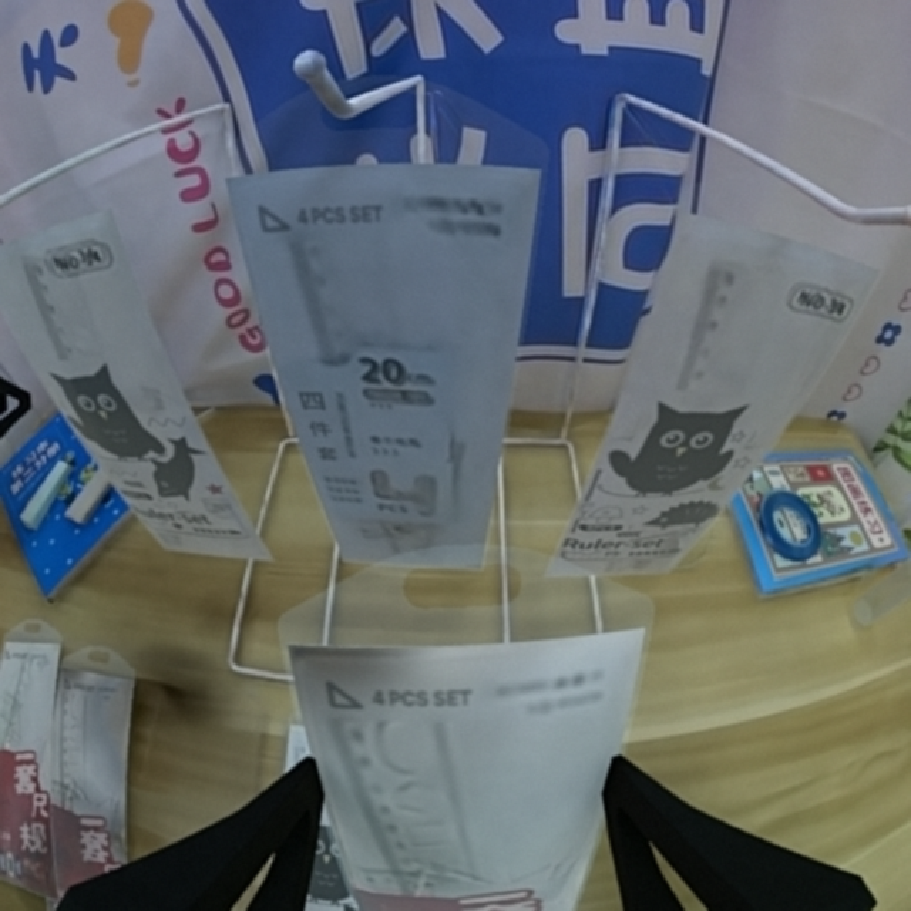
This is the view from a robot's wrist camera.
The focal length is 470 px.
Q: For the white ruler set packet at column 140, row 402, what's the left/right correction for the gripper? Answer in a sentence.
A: The lateral shift required before the jaws line up with the white ruler set packet at column 140, row 402 is 12.8 cm to the left.
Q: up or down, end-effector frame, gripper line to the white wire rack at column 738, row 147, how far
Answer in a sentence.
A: Aligning the fingers with the white wire rack at column 738, row 147, as seen in the wrist camera, takes a vertical move of 17.9 cm up.
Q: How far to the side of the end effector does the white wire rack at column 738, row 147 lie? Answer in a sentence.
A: Measured left/right from the fingertips, the white wire rack at column 738, row 147 sits 9.0 cm to the right.
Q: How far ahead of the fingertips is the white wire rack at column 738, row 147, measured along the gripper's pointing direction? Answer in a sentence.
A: The remaining forward travel before the fingers are even with the white wire rack at column 738, row 147 is 4.2 cm.
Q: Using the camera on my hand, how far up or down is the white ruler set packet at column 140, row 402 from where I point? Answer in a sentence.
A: The gripper's vertical error to the white ruler set packet at column 140, row 402, expressed in its own frame, is 9.2 cm up.
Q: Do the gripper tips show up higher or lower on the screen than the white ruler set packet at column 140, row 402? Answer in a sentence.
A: In the photo, the gripper tips appear lower than the white ruler set packet at column 140, row 402.
